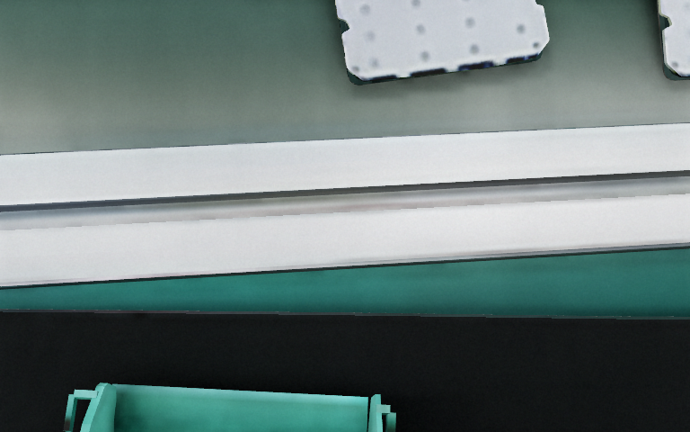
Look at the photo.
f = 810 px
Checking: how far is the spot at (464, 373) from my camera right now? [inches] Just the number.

8.3

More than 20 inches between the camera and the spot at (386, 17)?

No.

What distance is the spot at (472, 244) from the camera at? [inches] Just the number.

9.1

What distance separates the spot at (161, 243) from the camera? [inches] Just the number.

8.9

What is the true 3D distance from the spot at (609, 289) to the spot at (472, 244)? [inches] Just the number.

1.6

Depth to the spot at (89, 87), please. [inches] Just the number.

9.7

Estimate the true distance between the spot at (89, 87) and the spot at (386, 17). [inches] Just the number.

3.7

